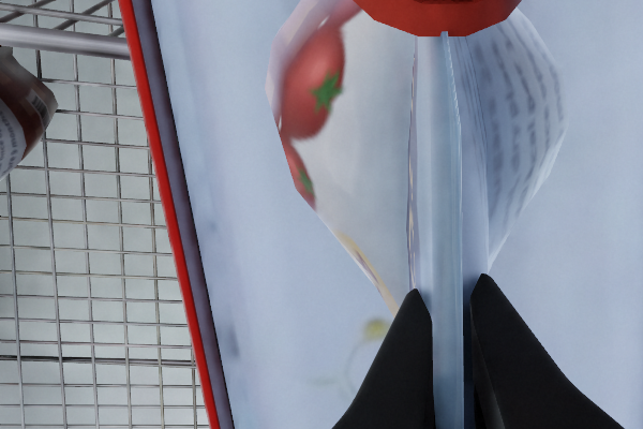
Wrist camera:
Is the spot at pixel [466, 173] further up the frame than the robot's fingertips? Yes.
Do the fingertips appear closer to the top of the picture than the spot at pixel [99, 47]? No.
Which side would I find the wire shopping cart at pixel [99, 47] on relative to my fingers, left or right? That's left.
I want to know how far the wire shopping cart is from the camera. About 315 mm from the camera.
